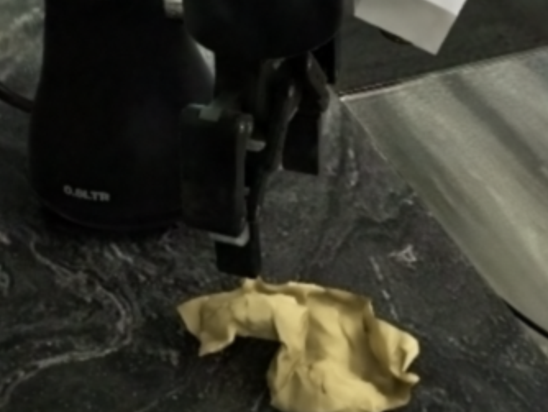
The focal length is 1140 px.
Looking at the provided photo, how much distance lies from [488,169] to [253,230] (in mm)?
1805

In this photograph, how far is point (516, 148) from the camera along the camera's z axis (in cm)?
234.9

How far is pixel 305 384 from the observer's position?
60.9 cm

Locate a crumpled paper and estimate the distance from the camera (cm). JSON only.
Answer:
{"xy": [350, 361], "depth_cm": 63.8}

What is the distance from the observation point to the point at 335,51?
0.607 meters

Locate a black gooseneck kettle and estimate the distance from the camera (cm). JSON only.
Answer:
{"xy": [94, 84], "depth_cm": 71.3}

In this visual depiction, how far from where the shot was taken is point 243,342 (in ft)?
2.197

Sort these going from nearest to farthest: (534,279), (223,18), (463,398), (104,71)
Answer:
(223,18) → (463,398) → (104,71) → (534,279)

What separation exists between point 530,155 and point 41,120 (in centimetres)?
171.8

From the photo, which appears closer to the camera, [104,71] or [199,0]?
[199,0]

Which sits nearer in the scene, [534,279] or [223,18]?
[223,18]

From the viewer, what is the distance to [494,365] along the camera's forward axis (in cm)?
64.6

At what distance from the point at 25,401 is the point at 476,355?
25.8 cm

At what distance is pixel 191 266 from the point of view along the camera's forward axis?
0.728 m

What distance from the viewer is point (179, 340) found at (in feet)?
2.208

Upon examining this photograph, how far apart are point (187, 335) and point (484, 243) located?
4.902 feet

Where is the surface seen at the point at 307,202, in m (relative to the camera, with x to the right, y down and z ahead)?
(0.023, -0.002, 0.778)

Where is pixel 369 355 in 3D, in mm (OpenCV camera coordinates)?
(54, 84, 640)

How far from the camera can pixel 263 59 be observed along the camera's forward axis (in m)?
0.505
